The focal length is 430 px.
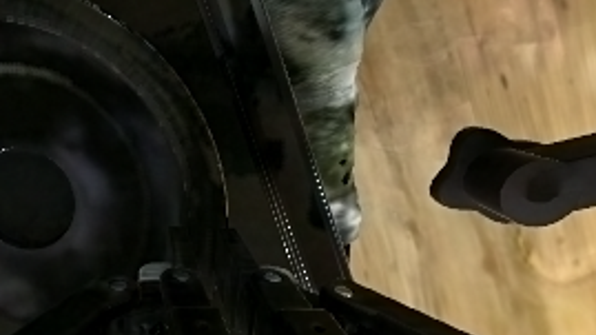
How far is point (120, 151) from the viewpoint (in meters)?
0.172

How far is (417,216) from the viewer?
1.325m

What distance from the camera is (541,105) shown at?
1323 millimetres

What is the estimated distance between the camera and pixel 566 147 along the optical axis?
9.01 inches

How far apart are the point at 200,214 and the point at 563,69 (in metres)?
1.317

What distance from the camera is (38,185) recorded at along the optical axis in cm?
17.3

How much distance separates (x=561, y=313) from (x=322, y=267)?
4.640 feet

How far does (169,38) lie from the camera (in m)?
0.215

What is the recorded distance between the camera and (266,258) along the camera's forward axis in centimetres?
25.8

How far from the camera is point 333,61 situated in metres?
0.289

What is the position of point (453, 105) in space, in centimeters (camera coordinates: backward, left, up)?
(-127.1, -32.2, 15.5)

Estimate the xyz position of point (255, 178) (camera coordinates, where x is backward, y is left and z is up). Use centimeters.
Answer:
(-24.5, 2.9, -0.6)

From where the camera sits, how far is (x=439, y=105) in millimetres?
1263

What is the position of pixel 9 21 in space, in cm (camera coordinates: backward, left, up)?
(-12.8, 10.3, 5.5)
